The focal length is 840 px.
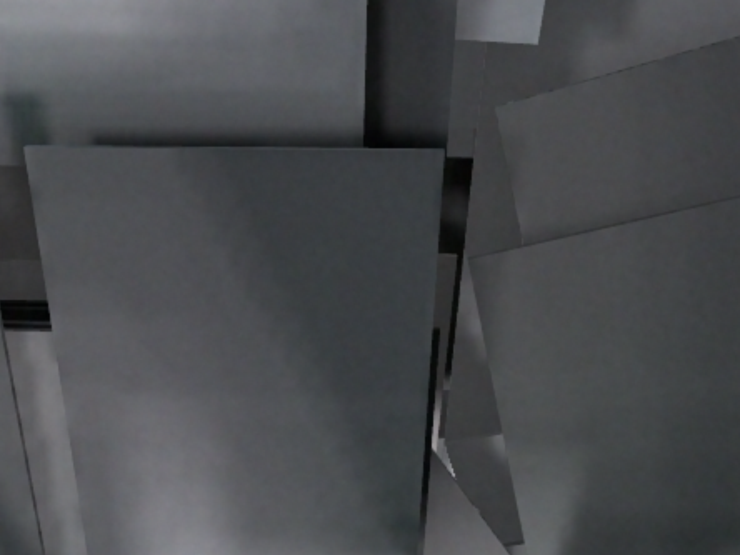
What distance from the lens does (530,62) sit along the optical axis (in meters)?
0.10

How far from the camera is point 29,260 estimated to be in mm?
87

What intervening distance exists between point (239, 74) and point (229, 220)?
0.01 meters

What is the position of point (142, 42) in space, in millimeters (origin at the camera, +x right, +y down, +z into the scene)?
(-20, -21, 74)

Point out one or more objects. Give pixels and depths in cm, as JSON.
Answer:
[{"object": "grey strip", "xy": [252, 350], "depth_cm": 7.9}]

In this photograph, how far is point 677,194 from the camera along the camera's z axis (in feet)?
0.28

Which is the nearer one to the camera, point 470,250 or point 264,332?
point 264,332

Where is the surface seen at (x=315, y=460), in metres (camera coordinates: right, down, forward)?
(-0.006, 0.019, 0.084)

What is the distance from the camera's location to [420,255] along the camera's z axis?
0.08 m

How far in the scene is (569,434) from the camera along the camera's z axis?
9.6cm

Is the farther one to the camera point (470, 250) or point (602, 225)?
point (470, 250)

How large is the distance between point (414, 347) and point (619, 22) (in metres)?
0.05

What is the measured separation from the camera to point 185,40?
7.4cm

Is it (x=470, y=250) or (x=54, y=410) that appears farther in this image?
(x=470, y=250)

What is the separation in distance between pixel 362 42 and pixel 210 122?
0.051 feet

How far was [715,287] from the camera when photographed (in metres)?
0.09

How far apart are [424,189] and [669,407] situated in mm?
42

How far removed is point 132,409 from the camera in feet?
0.27
